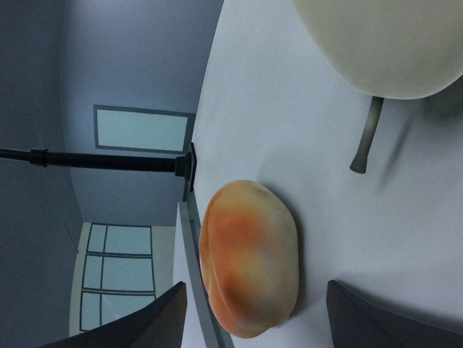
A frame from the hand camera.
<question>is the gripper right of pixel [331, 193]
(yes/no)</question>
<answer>No.</answer>
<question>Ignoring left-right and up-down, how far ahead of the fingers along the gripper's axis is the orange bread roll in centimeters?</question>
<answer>About 1.0 cm.</answer>
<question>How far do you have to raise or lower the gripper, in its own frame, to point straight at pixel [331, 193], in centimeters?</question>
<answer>4.5 cm up.</answer>
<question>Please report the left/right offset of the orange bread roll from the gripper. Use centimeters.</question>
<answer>0.5 cm right.</answer>
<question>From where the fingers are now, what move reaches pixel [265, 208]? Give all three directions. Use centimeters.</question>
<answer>0.4 cm right, 3.8 cm up, 1.7 cm forward.</answer>
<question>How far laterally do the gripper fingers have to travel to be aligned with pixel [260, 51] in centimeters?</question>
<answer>0.5 cm right.</answer>
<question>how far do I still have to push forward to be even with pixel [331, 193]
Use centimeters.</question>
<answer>About 0.5 cm.</answer>
